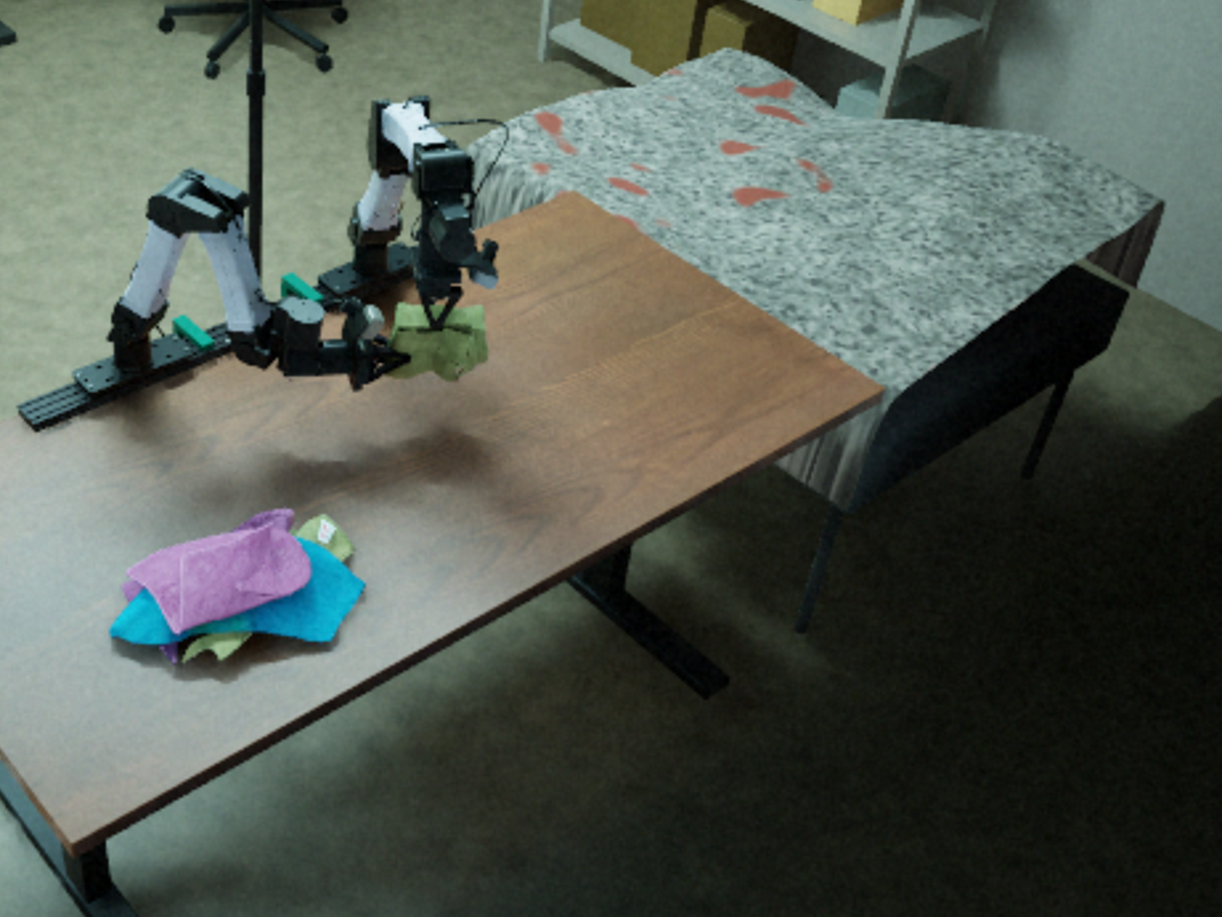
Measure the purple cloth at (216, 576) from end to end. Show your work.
Real size: about 22.7 cm
Endpoints: (153, 596), (304, 549)
Apparent size = sqrt((304 - 153)^2 + (596 - 549)^2) = 158 px
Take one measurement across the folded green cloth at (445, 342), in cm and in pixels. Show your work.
Real size: about 15.9 cm
Endpoints: (390, 340), (487, 344)
Apparent size = sqrt((487 - 390)^2 + (344 - 340)^2) = 97 px
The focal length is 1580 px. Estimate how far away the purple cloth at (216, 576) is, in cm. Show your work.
Distance = focal length * real size / apparent size = 1580 * 22.7 / 158 = 227.0 cm
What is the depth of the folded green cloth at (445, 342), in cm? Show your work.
Distance = focal length * real size / apparent size = 1580 * 15.9 / 97 = 259.0 cm
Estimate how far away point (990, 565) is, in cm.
350.6
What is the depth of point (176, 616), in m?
2.21
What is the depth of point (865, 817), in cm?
297.4
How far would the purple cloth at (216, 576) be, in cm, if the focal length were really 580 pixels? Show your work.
Distance = focal length * real size / apparent size = 580 * 22.7 / 158 = 83.3 cm
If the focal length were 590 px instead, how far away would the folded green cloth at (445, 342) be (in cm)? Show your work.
Distance = focal length * real size / apparent size = 590 * 15.9 / 97 = 96.7 cm
